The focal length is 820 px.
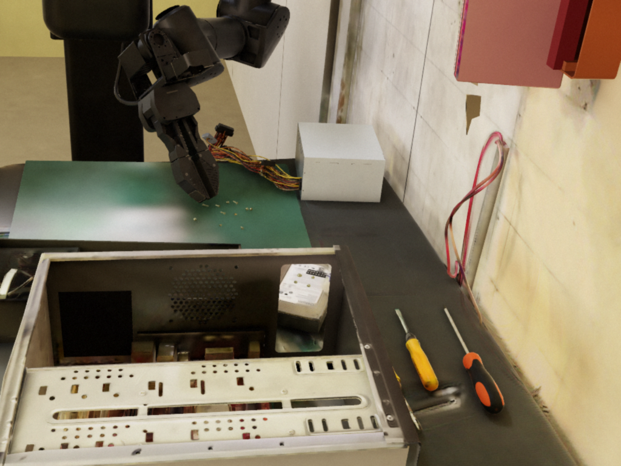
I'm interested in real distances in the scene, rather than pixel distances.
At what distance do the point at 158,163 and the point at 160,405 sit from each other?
0.815m

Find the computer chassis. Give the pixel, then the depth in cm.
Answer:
(177, 383), 71.3 cm

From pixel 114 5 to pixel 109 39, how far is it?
66 mm

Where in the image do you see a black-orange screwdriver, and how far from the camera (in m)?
(490, 400), 0.933 m

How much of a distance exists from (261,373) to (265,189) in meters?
0.688

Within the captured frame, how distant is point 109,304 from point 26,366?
145 mm

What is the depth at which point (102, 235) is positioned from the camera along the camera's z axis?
1.220m

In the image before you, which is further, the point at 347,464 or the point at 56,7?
the point at 56,7

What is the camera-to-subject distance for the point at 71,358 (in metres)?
0.938

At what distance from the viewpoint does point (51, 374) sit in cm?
71.3

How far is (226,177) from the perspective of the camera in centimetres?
141.7

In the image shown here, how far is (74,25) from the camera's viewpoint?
55.13 inches

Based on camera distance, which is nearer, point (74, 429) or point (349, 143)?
point (74, 429)

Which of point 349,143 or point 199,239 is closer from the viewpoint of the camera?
point 199,239

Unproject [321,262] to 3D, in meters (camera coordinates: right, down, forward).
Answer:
(0.013, 0.033, 0.922)

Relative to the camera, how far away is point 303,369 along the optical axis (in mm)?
739

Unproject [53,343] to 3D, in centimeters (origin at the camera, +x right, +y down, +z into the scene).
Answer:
(-29.1, 12.5, 92.5)

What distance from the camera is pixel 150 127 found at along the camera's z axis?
4.234ft

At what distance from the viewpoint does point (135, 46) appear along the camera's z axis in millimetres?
1298

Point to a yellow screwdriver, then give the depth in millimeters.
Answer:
[419, 358], 999 millimeters
